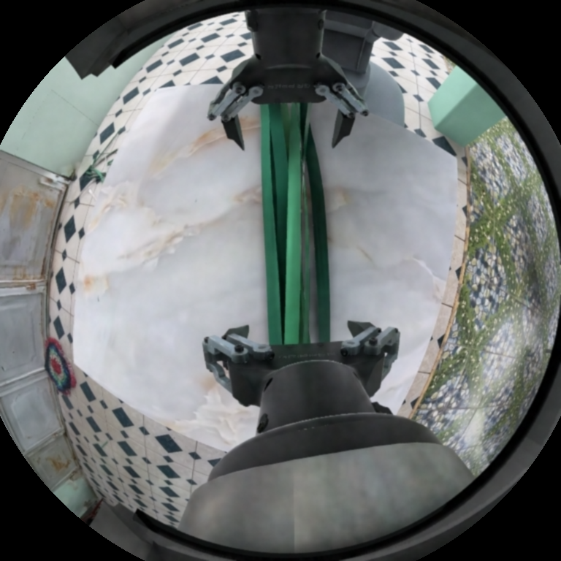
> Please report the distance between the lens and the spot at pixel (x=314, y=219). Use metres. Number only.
0.25
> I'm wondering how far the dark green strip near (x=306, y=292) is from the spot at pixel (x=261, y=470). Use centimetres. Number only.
20
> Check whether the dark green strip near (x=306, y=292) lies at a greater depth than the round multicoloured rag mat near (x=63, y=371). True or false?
False
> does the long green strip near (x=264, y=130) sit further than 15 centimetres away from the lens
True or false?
True
